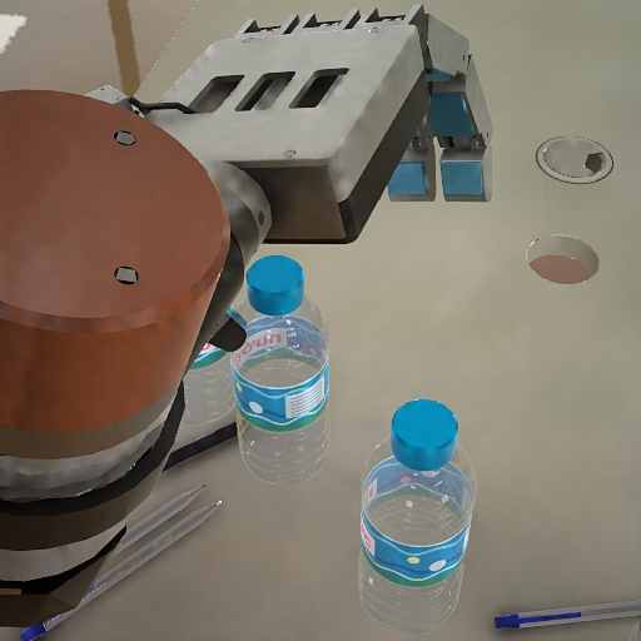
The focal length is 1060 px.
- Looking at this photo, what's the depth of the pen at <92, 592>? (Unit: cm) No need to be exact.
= 61
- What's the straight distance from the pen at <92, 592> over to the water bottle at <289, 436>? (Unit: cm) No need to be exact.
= 14
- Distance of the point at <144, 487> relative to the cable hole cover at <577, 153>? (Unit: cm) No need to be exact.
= 71
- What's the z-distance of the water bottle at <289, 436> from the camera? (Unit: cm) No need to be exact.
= 63
